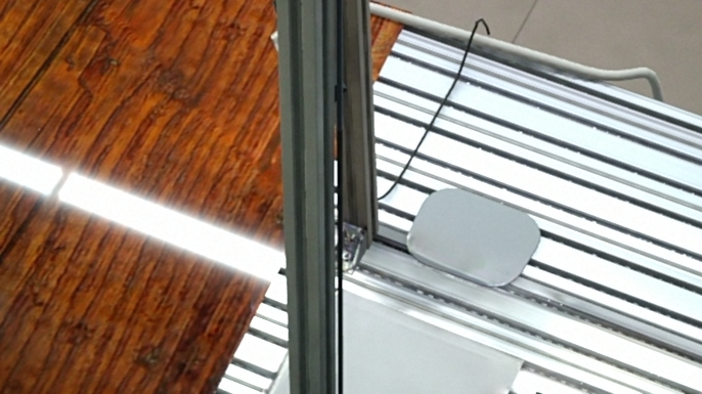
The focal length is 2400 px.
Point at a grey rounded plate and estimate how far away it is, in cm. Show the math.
Position in the image: (461, 233)
Opposite edges: (415, 216), (529, 259)
Size in pixels = sqrt((529 - 415)^2 + (259 - 216)^2) = 122 px
True size ≈ 13.1 cm
Distance = focal length * true size / size in pixels = 2400 * 13.1 / 122 = 257.7 cm
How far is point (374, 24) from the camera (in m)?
2.73
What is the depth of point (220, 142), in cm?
261.7
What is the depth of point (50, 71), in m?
2.68
